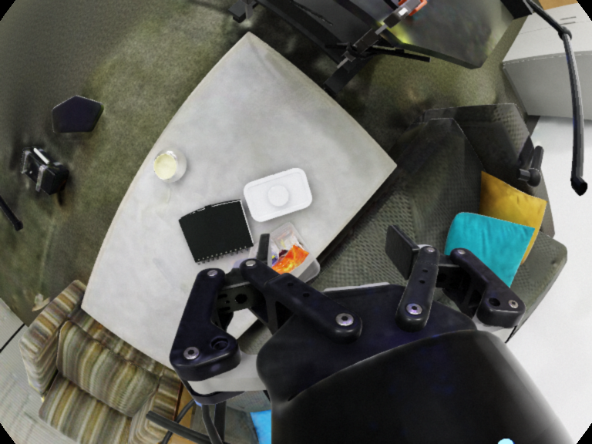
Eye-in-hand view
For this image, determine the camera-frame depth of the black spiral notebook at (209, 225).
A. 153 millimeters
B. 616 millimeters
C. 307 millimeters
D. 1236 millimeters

B

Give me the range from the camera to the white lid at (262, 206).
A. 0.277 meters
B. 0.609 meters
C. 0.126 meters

B

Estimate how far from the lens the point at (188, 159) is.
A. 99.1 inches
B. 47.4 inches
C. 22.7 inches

C

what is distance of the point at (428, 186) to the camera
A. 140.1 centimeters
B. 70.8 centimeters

B

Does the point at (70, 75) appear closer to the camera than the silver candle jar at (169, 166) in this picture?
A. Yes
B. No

B

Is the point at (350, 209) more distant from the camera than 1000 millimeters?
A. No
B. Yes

A

